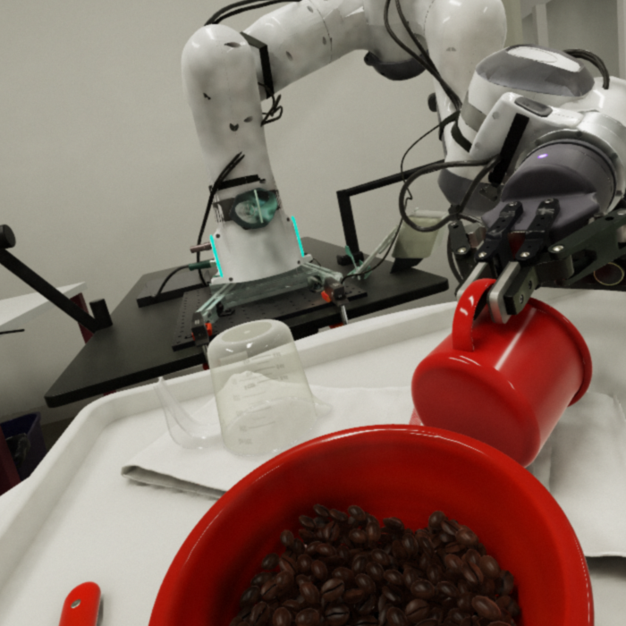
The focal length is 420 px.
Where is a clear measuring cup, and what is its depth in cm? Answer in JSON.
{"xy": [246, 360], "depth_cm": 30.7}
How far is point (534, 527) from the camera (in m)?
0.17
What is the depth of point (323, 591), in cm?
18.3
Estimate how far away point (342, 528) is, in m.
0.22
